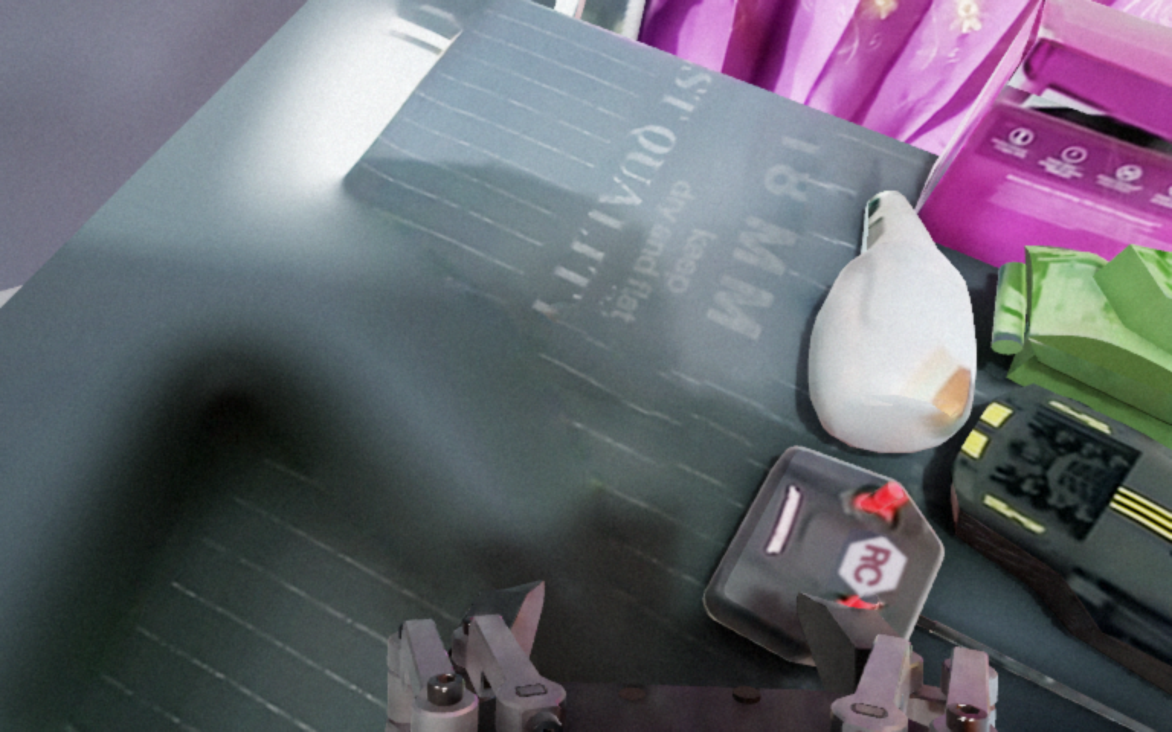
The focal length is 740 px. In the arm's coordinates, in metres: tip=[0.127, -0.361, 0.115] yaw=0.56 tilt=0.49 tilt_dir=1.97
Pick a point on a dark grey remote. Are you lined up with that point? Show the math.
Dark grey remote: pixel (804, 500)
Spot straight below the gripper: (639, 632)
Error right in the image ≈ 0.063 m
Error up in the image ≈ 0.051 m
Image right, in the arm's axes = (cos(yaw), sin(yaw)) = (cos(0.56), sin(0.56)) = (0.847, 0.531)
Image up, in the arm's axes = (-sin(yaw), cos(yaw)) = (-0.531, 0.847)
Move = error right × image right + error up × image up = 0.063 × (0.847, 0.531) + 0.051 × (-0.531, 0.847) = (0.026, 0.077) m
Goal = tip + move = (0.127, -0.361) + (0.026, 0.077) = (0.153, -0.284) m
Distance to move = √(0.026² + 0.077²) = 0.081 m
Lined up (within 0.02 m)? 0.081 ≥ 0.02, so no
